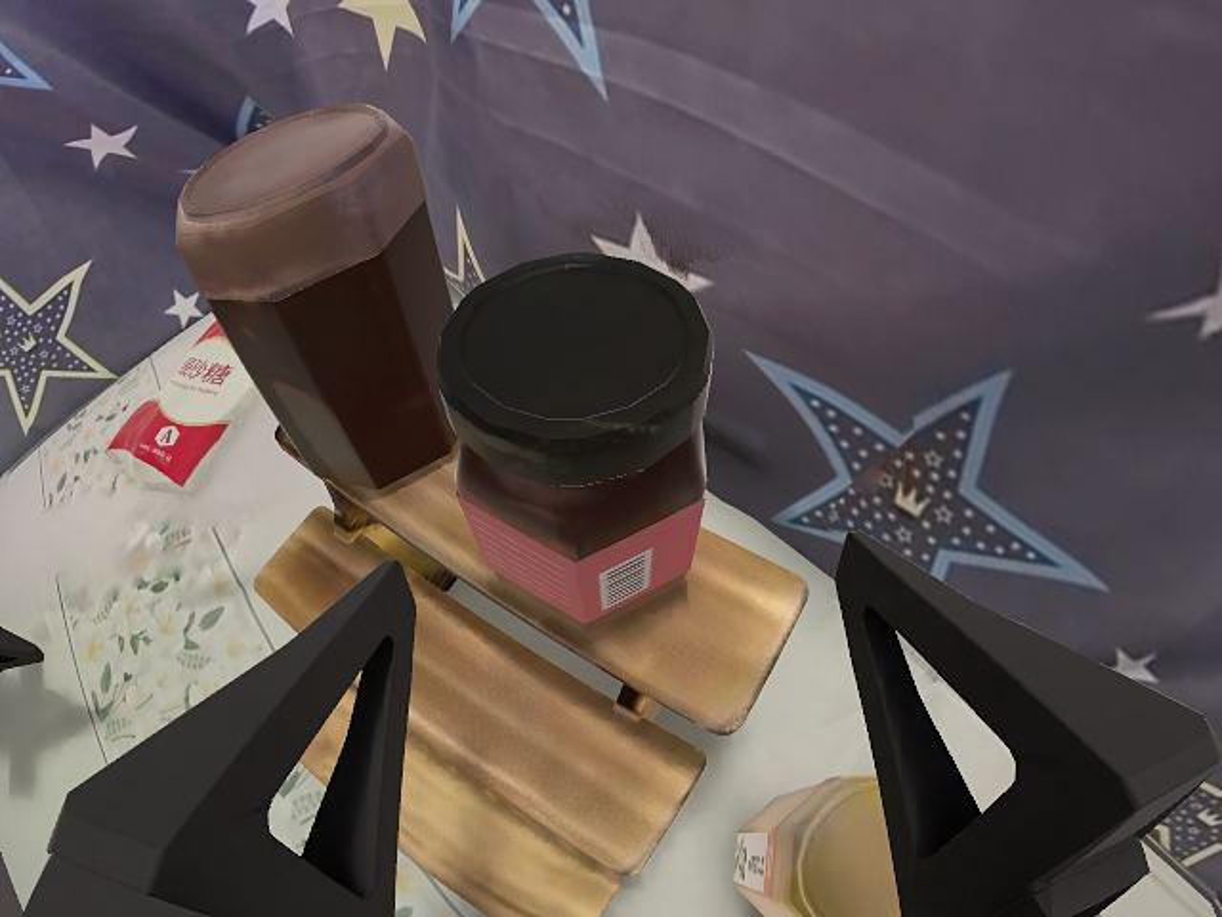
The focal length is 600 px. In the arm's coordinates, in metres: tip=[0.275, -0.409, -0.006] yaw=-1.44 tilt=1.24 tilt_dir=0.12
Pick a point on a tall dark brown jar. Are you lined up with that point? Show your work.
Tall dark brown jar: at (382, 421)
Where the gripper would land, going straight down: (625, 662)
Error right in the image ≈ -0.069 m
Error up in the image ≈ 0.066 m
Image right, in the arm's axes = (cos(yaw), sin(yaw)) = (cos(-1.44), sin(-1.44)) = (0.130, -0.991)
Image up, in the arm's axes = (-sin(yaw), cos(yaw)) = (0.991, 0.130)
Move = error right · image right + error up · image up = -0.069 · (0.130, -0.991) + 0.066 · (0.991, 0.130) = (0.056, 0.077) m
Goal = tip + move = (0.275, -0.409) + (0.056, 0.077) = (0.331, -0.332) m
Distance to move = √(0.056² + 0.077²) = 0.095 m
Lined up (within 0.02 m)? 0.095 ≥ 0.02, so no
